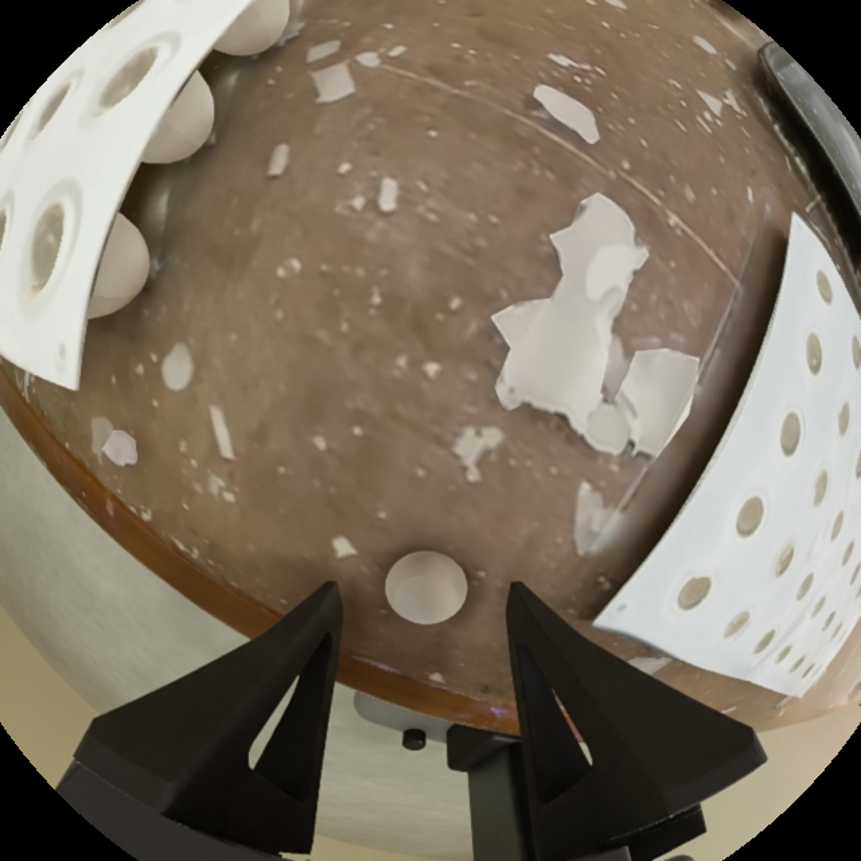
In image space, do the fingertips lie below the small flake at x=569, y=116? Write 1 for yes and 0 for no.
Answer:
1.
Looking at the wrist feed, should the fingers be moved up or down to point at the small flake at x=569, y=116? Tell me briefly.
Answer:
Needs to go up.
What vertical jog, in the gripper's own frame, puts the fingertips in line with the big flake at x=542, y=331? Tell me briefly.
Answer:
Approximately 2.8 in up.
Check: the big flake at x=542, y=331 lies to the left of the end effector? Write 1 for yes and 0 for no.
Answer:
0
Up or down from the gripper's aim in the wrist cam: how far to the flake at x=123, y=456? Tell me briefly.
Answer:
I'd say 1.3 in up.
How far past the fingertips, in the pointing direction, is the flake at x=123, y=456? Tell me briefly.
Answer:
0.8 in along the approach axis.
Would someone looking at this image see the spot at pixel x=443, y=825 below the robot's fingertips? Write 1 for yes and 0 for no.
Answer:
1.
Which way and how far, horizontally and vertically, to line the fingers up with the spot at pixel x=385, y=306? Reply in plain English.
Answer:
0.4 in to the left and 3.1 in up, then it's aligned.
